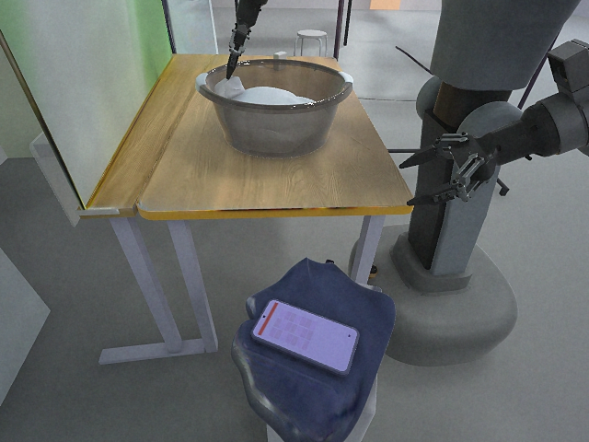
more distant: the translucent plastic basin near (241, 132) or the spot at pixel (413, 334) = The spot at pixel (413, 334)
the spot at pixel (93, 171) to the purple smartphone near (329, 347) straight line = 606 millimetres
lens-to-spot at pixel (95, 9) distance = 757 millimetres
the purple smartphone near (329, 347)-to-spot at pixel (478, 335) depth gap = 527 millimetres
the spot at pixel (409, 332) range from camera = 1015 millimetres
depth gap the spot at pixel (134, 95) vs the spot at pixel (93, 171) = 299 millimetres
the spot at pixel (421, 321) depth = 1019 millimetres
